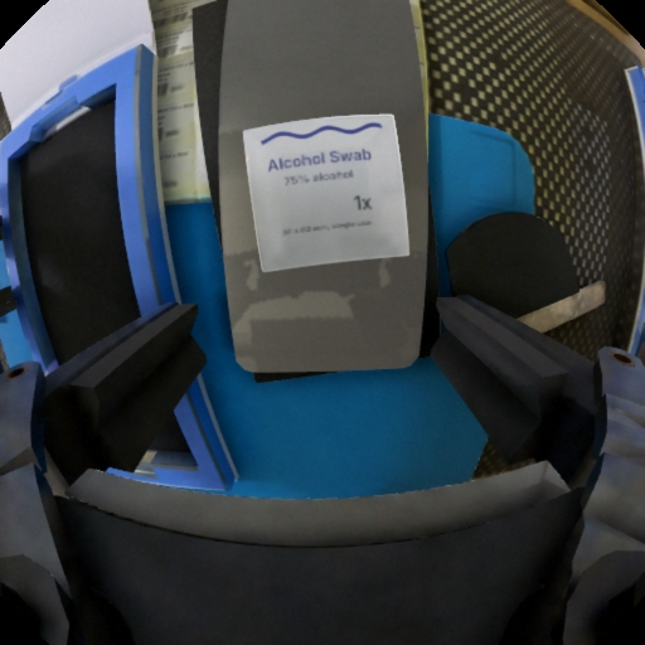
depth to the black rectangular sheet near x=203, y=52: 72 millimeters
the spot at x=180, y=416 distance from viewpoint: 110 millimeters
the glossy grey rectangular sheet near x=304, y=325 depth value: 108 millimeters
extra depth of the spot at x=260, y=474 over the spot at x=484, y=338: 80 millimeters
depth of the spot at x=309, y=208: 91 millimeters
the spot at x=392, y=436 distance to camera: 133 millimeters
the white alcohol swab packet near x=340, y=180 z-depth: 88 millimeters
